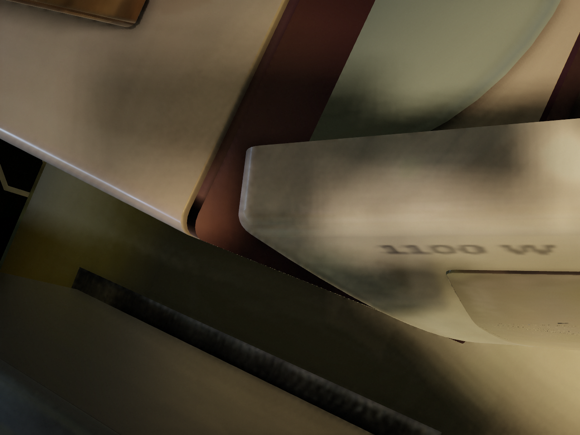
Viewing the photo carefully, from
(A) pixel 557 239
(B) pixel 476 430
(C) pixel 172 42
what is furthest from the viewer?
(B) pixel 476 430

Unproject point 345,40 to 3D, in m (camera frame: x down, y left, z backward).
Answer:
(-0.052, -0.016, -0.199)

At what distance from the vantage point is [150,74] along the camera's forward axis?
0.634 feet

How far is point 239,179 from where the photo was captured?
0.183 meters

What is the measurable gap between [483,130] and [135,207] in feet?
0.318

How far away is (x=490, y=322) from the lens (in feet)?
0.762

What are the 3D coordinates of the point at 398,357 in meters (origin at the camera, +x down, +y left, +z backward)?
(0.093, -0.072, -0.452)

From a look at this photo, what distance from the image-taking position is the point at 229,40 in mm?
182

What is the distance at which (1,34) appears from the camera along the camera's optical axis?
0.233 metres

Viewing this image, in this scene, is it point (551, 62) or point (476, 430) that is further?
point (476, 430)

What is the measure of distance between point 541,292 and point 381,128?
259 millimetres

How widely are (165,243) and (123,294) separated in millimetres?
57

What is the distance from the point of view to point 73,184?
2.113ft

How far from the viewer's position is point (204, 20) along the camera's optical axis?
0.618 feet

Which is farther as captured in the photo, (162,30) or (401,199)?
(162,30)

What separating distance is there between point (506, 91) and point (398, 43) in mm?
78

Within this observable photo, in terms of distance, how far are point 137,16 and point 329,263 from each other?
0.296 ft

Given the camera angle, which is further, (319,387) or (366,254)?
(319,387)

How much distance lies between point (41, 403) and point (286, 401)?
0.638 ft

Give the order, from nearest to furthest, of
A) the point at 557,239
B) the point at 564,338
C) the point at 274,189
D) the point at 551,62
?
the point at 557,239
the point at 274,189
the point at 564,338
the point at 551,62

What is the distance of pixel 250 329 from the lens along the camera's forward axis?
20.13 inches

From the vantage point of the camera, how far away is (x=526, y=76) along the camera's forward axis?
39.4 centimetres

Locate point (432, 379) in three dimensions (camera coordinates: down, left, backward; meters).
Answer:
(0.104, -0.092, -0.437)
